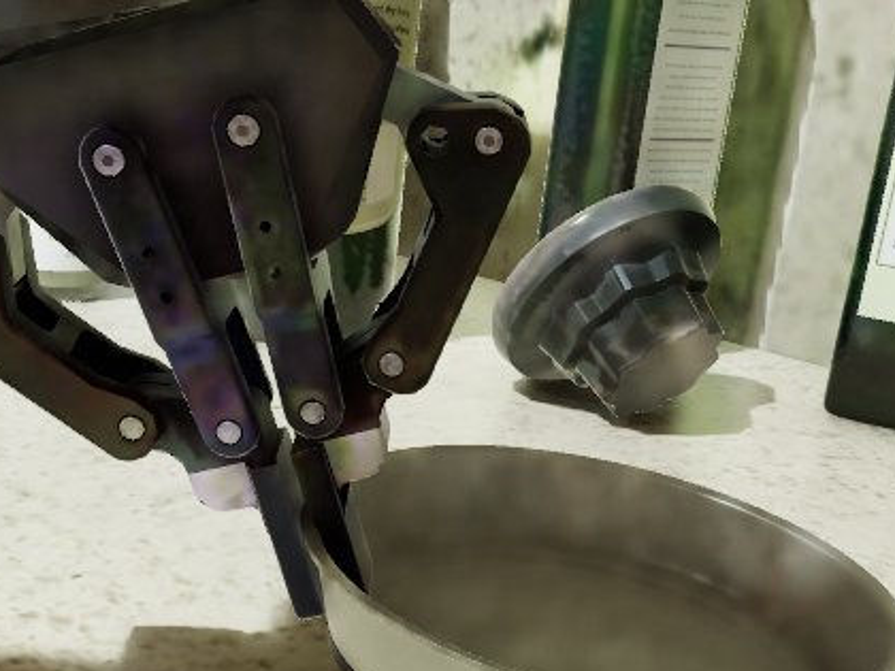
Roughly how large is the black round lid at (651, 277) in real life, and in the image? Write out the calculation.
Physical span: about 8.7 cm
Opposite edges: (551, 378), (713, 216)
Span in pixels = sqrt((713 - 551)^2 + (378 - 216)^2) = 229 px
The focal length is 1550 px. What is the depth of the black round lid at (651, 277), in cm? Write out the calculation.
Distance = focal length * physical span / span in pixels = 1550 * 8.7 / 229 = 58.9 cm
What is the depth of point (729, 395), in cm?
61.0
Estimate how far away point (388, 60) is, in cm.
28.8
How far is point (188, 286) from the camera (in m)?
0.294
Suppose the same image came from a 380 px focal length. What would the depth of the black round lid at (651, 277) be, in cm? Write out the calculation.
Distance = focal length * physical span / span in pixels = 380 * 8.7 / 229 = 14.4 cm
